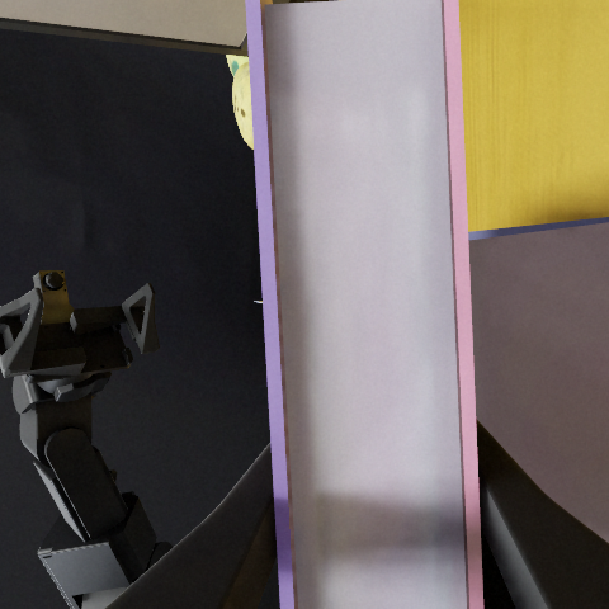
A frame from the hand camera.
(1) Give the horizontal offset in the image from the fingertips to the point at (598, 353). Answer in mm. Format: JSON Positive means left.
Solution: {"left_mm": -96}
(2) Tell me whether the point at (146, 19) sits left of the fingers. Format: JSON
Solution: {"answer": true}
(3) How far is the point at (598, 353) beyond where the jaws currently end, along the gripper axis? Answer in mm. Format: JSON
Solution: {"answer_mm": 102}
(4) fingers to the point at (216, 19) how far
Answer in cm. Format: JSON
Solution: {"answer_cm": 43.0}
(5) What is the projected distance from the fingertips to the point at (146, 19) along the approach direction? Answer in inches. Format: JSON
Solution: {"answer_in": 15.9}
